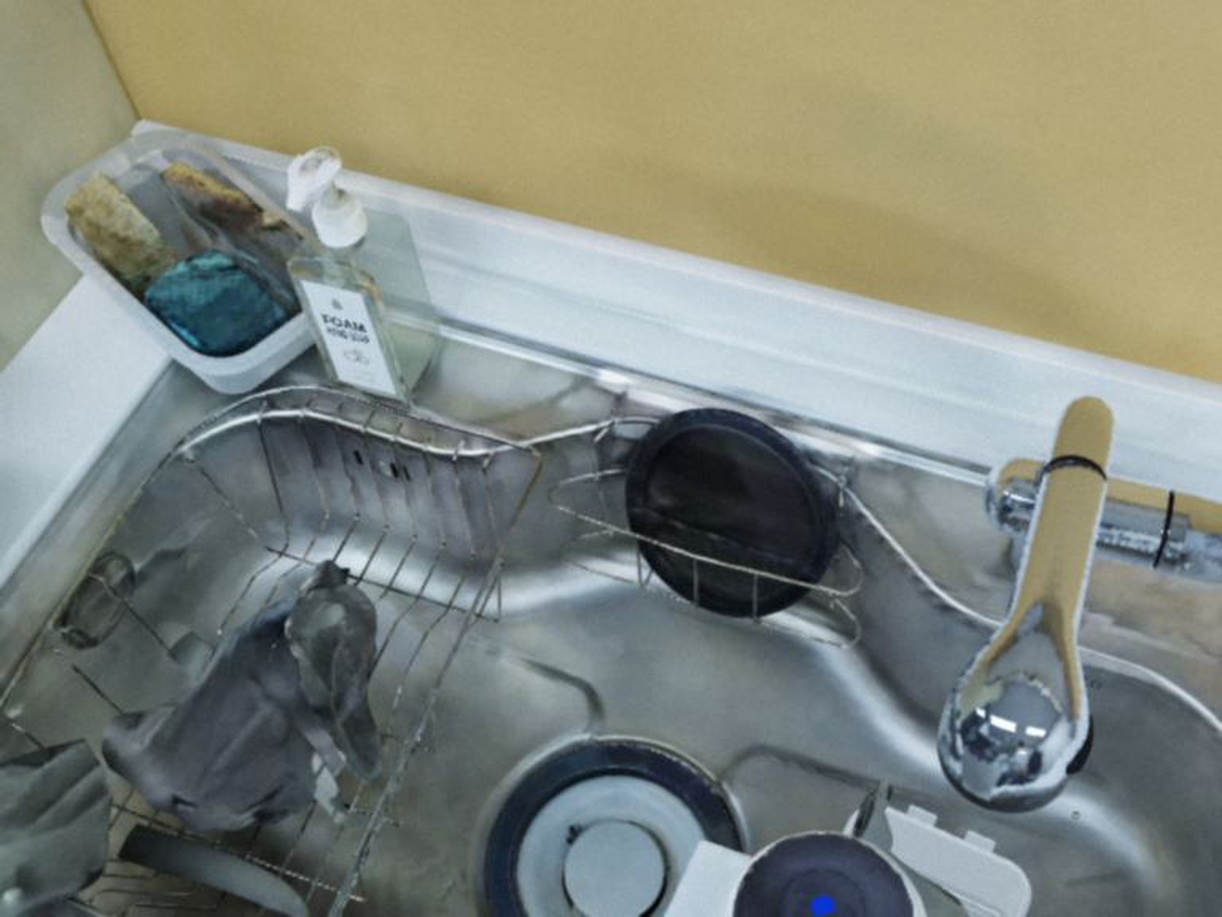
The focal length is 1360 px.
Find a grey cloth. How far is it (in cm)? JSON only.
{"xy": [242, 750], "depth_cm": 93.4}
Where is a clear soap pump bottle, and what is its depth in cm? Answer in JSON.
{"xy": [369, 280], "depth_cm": 88.6}
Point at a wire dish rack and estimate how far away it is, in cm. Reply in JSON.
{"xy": [454, 650], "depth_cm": 88.4}
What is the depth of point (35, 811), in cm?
83.7
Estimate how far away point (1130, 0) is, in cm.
68.5
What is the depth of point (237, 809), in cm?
91.1
